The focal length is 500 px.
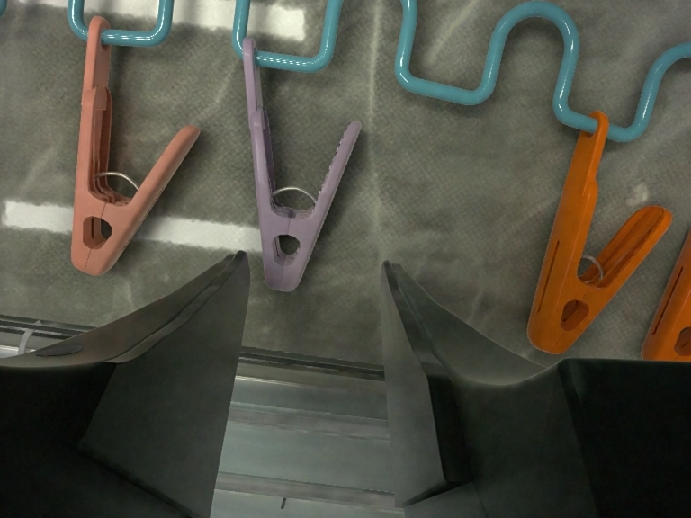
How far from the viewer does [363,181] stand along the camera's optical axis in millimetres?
167

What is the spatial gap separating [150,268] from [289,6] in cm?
9.7

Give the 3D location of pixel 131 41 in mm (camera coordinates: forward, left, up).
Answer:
(145, 61, 63)

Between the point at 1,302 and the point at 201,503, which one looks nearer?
the point at 201,503

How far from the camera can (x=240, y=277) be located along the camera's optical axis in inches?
5.45

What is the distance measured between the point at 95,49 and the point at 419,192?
106 millimetres

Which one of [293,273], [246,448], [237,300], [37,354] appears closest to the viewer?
[37,354]

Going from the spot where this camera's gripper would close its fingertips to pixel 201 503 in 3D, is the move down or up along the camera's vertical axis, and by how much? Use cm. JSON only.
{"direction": "down", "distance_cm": 5.4}

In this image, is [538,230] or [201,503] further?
[538,230]

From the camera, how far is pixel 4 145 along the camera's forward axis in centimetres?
16.4

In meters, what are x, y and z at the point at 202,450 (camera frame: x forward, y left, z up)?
(0.108, 0.031, -0.041)

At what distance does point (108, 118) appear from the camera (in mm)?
159

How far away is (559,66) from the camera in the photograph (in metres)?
0.159

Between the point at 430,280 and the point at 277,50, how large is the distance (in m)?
0.090

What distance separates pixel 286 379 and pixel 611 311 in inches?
4.66

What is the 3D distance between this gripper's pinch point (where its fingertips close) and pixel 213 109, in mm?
61

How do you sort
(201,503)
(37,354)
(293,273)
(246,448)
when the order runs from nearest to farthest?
(37,354)
(201,503)
(293,273)
(246,448)

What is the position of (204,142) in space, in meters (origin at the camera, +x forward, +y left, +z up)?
(0.164, 0.046, 0.038)

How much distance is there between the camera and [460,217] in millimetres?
170

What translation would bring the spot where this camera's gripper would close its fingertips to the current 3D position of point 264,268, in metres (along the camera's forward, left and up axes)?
(0.019, 0.017, -0.004)

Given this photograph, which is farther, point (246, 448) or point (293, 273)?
point (246, 448)

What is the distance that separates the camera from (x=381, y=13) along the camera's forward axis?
0.510ft

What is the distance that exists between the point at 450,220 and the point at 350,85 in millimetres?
55

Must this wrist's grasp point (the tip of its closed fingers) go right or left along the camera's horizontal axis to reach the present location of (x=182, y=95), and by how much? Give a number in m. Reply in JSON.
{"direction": "left", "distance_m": 0.043}

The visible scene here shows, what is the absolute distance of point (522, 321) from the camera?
0.584 ft

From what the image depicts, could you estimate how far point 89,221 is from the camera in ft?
0.523

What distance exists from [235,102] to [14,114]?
0.071m
